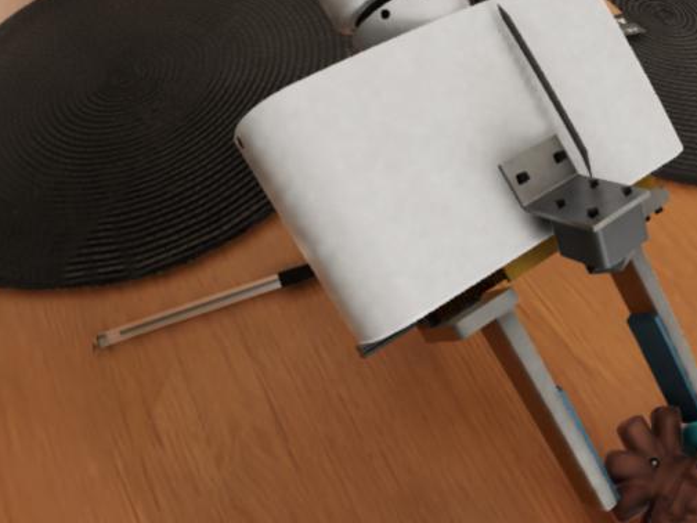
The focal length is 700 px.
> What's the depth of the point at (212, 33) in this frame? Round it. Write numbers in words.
fifty-five centimetres
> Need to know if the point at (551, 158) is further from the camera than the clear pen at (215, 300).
no
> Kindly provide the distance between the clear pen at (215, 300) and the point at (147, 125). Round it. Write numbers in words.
seventeen centimetres
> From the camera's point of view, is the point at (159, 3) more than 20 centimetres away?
yes
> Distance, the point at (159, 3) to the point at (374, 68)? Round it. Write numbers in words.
forty-three centimetres
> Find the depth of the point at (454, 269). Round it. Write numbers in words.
twenty-three centimetres
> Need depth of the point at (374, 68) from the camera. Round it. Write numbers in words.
twenty-three centimetres
